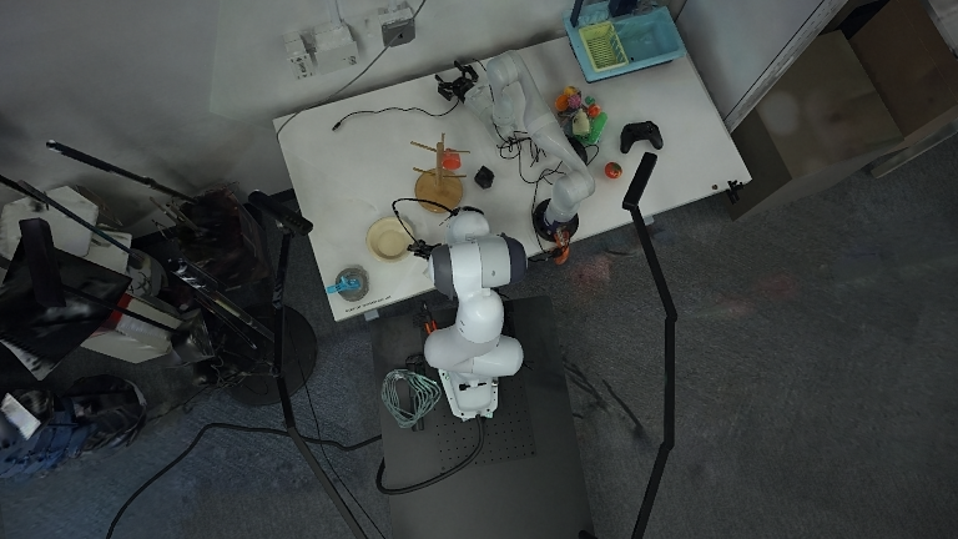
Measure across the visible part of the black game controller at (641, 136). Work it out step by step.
Actual span ≈ 14.7 cm
Edges: (619, 139), (660, 134)
Span in pixels = √((660 − 619)² + (139 − 134)²) = 41 px
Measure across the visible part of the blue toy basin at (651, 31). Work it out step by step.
Actual span ≈ 40.0 cm
Edges: (570, 45), (672, 18)
Span in pixels = √((672 − 570)² + (45 − 18)²) = 106 px
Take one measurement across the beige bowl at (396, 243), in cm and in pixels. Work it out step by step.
Actual span ≈ 15.7 cm
Edges: (389, 217), (389, 263)
Span in pixels = 263 − 217 = 46 px
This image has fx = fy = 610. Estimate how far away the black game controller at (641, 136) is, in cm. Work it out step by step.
Depth = focal length × actual span ÷ span in pixels = 610 × 14.7 ÷ 41 = 218.7 cm
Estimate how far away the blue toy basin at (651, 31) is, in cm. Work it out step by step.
Depth = focal length × actual span ÷ span in pixels = 610 × 40.0 ÷ 106 = 230.2 cm
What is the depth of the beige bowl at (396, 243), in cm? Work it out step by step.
Depth = focal length × actual span ÷ span in pixels = 610 × 15.7 ÷ 46 = 208.2 cm
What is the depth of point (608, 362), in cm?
273.7
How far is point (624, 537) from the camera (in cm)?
254.8
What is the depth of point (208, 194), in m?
2.36
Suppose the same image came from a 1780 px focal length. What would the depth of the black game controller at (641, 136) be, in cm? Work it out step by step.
Depth = focal length × actual span ÷ span in pixels = 1780 × 14.7 ÷ 41 = 638.2 cm
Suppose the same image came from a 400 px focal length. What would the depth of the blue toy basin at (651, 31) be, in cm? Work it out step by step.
Depth = focal length × actual span ÷ span in pixels = 400 × 40.0 ÷ 106 = 150.9 cm
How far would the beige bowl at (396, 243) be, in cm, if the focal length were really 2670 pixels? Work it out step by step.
Depth = focal length × actual span ÷ span in pixels = 2670 × 15.7 ÷ 46 = 911.3 cm
